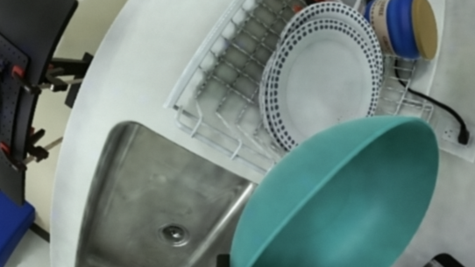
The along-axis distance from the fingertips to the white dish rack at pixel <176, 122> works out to 100 millimeters.
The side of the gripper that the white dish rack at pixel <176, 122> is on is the left.
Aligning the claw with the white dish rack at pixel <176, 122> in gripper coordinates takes 51 millimeters left and 58 millimeters up.
